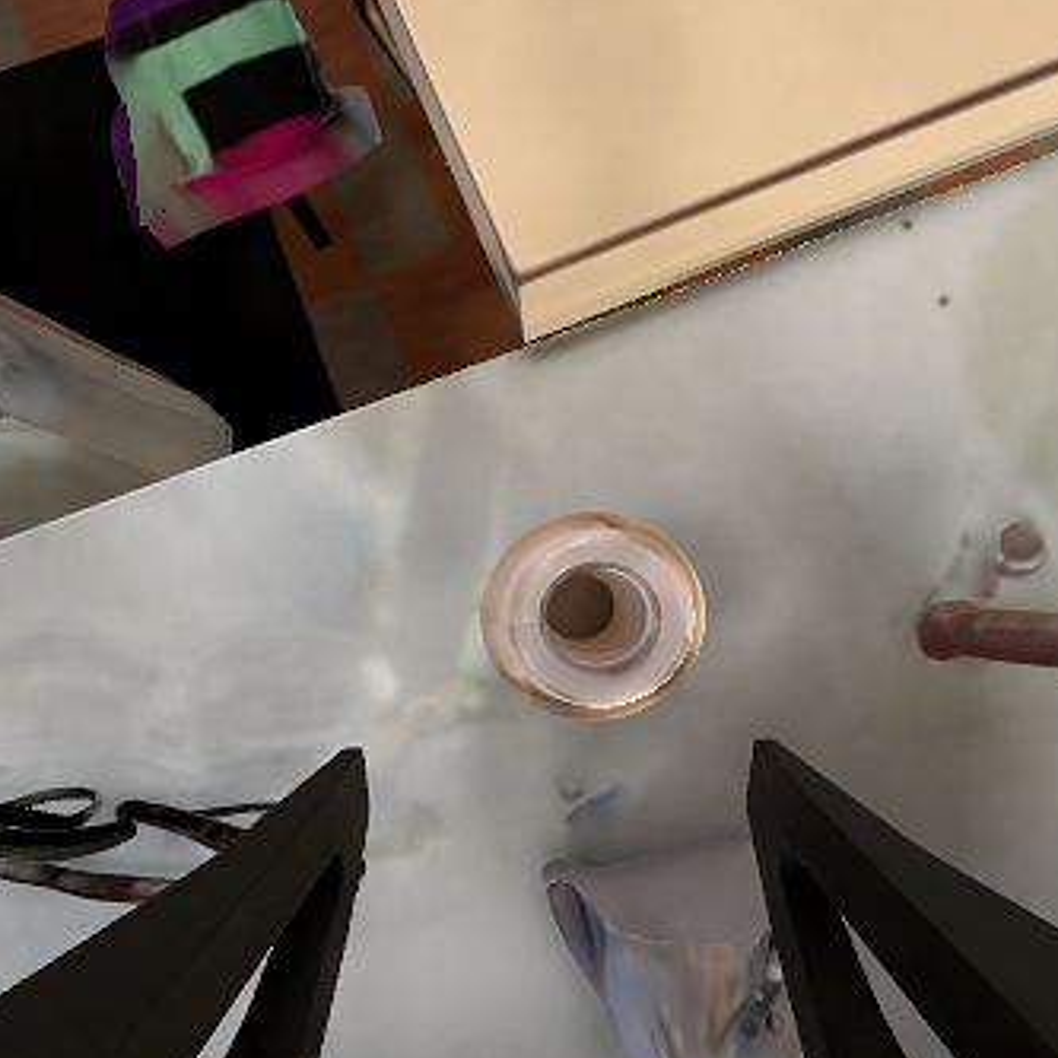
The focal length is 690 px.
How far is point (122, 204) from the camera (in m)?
0.567
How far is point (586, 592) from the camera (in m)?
0.158
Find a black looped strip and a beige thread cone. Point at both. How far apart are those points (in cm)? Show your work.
Black looped strip: pixel (36, 830), depth: about 16.8 cm
Beige thread cone: pixel (586, 617), depth: about 15.7 cm
Offset in the image plane: about 14.4 cm
Depth offset = 16.8 - 15.7 = 1.1 cm
Distance = sqrt(offset in the image plane^2 + depth offset^2) = sqrt(14.4^2 + 1.1^2) = 14.4 cm
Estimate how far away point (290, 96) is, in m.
0.564
